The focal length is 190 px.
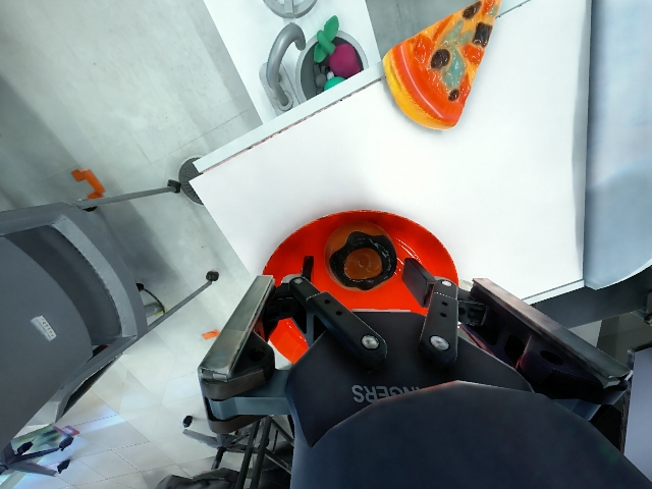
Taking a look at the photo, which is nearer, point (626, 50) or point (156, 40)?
point (626, 50)

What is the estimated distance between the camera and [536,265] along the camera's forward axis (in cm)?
18.7

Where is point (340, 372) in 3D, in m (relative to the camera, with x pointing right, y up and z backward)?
(0.005, -0.043, -0.065)

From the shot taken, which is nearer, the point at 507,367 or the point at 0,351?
the point at 507,367

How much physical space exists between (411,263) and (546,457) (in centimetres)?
12.6

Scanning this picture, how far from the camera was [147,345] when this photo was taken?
1.298 m

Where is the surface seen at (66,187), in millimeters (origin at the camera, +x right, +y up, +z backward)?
(-1255, 274, -936)

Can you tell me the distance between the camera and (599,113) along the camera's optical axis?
0.139 m

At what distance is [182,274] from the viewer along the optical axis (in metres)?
1.110

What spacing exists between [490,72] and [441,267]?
0.145 meters

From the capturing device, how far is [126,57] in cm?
76.5

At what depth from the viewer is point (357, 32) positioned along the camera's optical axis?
408 mm

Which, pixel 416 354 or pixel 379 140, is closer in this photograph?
pixel 416 354

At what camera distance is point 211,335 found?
50.06 inches

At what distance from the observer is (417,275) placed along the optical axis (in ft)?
0.451

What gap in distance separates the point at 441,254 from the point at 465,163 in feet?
0.244

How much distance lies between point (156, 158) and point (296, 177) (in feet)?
3.657

